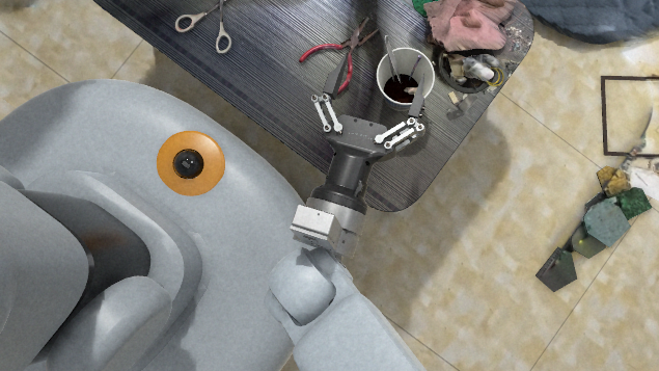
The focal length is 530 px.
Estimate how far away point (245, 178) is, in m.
0.779
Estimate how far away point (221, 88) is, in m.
0.789
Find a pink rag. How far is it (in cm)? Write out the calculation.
Location: (462, 18)
Endpoints: (426, 12), (513, 8)
Size in the image = √((513 − 426)² + (12 − 8)²) = 87 px
True size ≈ 13.2 cm
Depth = focal length × true size ÷ size in the image = 530 × 13.2 ÷ 87 = 80.4 cm
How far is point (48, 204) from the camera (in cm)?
56.2
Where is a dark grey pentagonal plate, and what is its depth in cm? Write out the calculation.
Location: (553, 268)
Endpoints: (548, 286), (572, 256)
Size in the image = √((572 − 548)² + (286 − 256)²) = 38 px
True size ≈ 7.8 cm
Depth = focal length × true size ÷ size in the image = 530 × 7.8 ÷ 38 = 108.8 cm
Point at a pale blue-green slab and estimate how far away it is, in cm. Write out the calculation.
Location: (603, 219)
Endpoints: (595, 203), (615, 242)
Size in the image = √((615 − 595)² + (242 − 203)²) = 44 px
True size ≈ 8.7 cm
Depth = focal length × true size ÷ size in the image = 530 × 8.7 ÷ 44 = 104.8 cm
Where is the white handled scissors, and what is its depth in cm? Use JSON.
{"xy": [222, 34], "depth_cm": 78.8}
